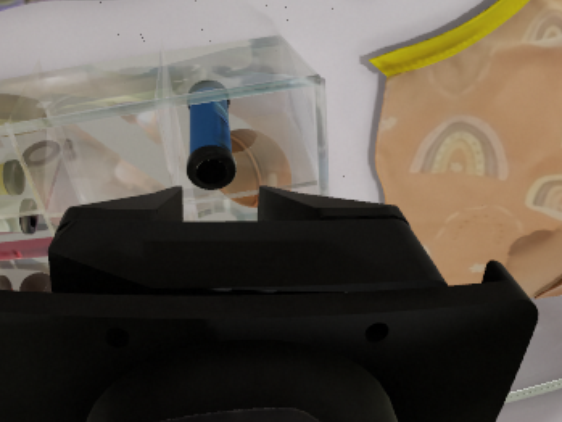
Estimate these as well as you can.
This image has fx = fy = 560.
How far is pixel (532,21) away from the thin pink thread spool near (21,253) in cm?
28.2 centimeters
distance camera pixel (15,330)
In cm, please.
7.8 centimeters
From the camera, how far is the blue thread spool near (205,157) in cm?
19.9 centimeters
